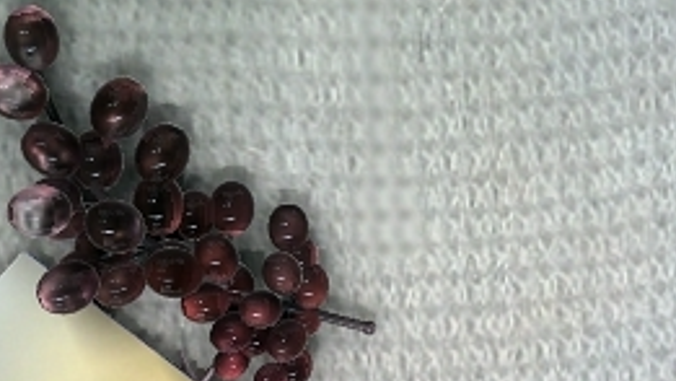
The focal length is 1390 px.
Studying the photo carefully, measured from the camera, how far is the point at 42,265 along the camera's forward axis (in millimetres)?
466

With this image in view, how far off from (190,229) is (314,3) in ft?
0.270

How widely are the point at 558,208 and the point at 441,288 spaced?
0.154ft

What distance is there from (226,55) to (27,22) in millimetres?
62

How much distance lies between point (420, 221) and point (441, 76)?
0.159ft

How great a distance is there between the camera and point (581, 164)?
0.447 meters

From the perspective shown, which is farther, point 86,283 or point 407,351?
point 407,351

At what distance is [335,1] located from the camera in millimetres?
445

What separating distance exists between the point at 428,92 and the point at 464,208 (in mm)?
40

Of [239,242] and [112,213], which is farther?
[239,242]

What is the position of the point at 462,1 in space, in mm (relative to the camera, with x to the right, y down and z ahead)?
(40, -60, 441)

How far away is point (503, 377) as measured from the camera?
18.24 inches

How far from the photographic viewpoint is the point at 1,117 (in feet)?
1.523

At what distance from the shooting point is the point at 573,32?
0.439 meters

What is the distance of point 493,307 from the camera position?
459 mm

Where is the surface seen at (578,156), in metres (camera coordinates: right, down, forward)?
(0.078, -0.011, 0.446)

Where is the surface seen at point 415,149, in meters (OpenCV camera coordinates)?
(0.025, -0.013, 0.452)

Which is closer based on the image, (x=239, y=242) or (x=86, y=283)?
(x=86, y=283)

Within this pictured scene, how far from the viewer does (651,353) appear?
0.456 m

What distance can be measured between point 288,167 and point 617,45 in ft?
0.373

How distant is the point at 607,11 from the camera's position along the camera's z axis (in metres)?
0.436
